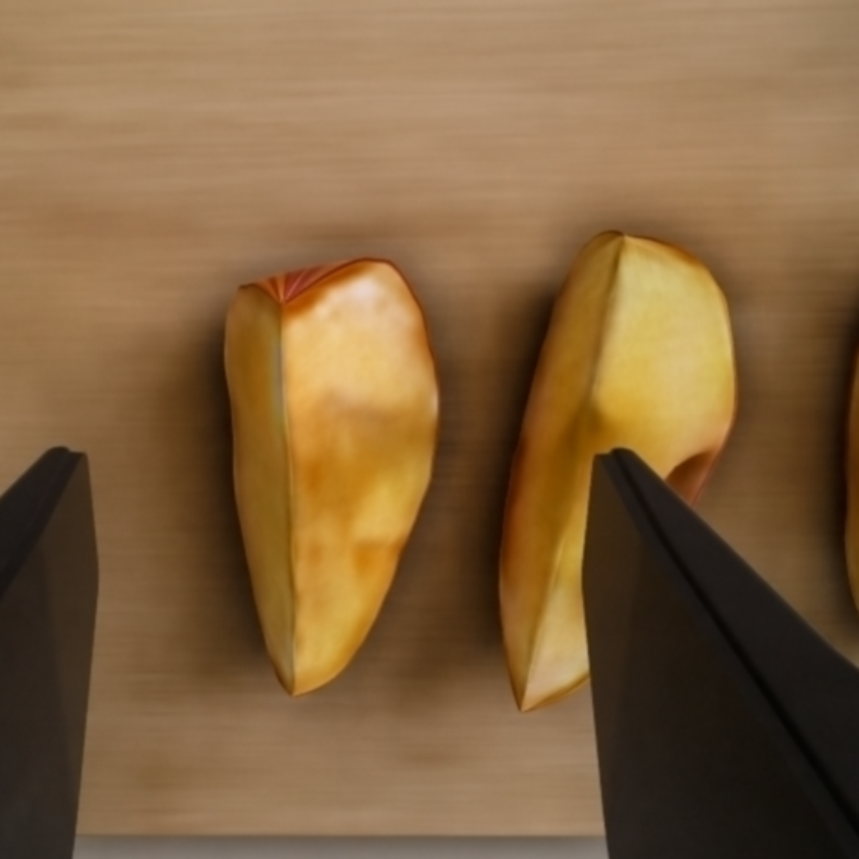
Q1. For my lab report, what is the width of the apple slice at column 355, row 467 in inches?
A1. about 1.0 inches

